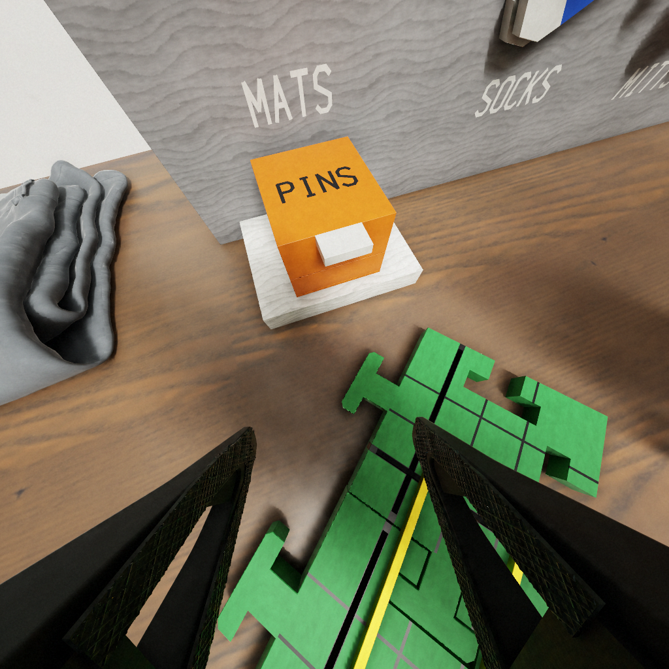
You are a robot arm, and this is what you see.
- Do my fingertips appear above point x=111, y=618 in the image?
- Yes.
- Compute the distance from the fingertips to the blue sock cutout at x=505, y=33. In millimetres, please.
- 284 mm.
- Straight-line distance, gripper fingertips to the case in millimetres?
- It's 102 mm.
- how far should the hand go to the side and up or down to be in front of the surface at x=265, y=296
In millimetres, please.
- I'd say 56 mm left and 42 mm up.
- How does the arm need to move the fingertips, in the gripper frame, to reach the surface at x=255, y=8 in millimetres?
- About 39 mm left, 195 mm up and 91 mm forward.
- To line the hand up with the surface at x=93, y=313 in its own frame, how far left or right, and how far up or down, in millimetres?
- The alignment correction needed for the surface at x=93, y=313 in the tool frame is 213 mm left and 26 mm up.
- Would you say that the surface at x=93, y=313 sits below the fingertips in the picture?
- No.
